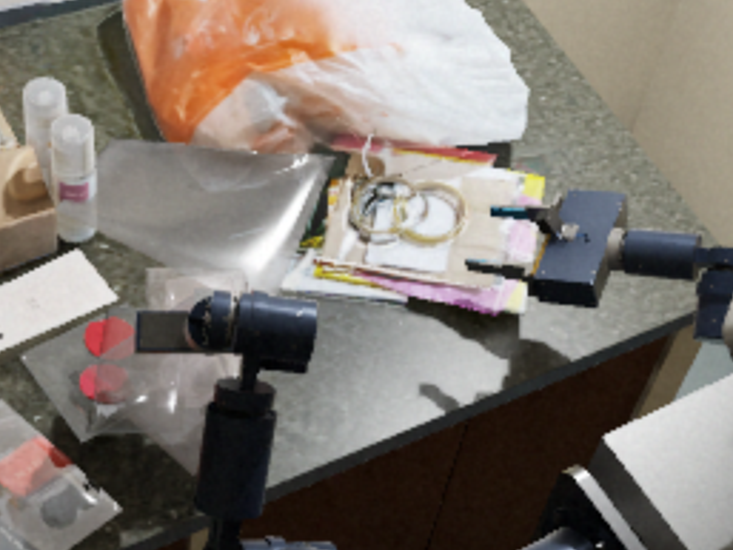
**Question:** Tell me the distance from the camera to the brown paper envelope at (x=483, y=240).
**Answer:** 1.97 metres

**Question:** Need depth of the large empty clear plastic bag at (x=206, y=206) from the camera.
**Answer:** 1.93 metres

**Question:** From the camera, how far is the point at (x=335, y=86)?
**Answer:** 1.97 metres

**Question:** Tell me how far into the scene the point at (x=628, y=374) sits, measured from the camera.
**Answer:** 2.17 metres

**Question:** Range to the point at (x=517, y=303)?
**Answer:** 1.92 metres

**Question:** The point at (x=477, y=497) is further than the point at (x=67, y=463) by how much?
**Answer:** 0.54 metres

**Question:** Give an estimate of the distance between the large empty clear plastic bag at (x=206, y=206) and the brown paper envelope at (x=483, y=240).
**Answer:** 0.37 metres

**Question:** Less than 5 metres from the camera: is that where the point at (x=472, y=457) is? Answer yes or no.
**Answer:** yes

